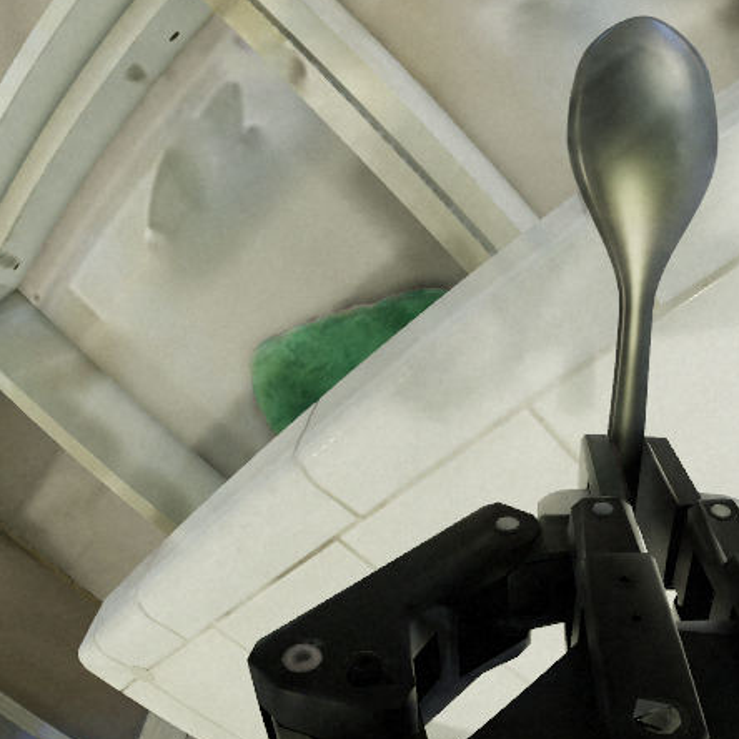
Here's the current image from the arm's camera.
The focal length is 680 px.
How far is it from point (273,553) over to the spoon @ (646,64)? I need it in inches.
10.5 inches.
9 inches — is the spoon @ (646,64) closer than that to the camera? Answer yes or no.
Yes.
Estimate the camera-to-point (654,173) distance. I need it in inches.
5.2 inches.
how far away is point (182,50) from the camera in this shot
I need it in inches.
15.1 inches.
